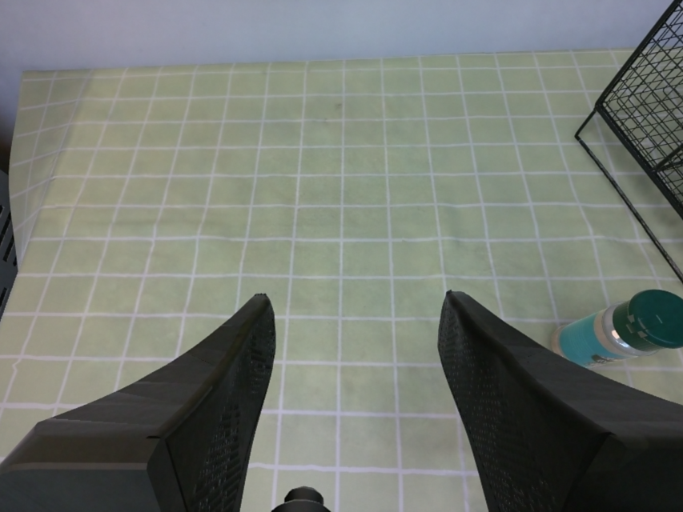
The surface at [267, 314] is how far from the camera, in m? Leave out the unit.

0.108

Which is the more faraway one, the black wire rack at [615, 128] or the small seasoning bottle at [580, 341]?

black wire rack

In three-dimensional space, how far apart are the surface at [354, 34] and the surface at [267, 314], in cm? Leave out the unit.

44.0

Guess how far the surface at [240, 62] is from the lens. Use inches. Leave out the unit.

18.6

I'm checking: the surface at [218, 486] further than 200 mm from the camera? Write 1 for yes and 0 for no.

0

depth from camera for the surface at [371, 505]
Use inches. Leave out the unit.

10.6

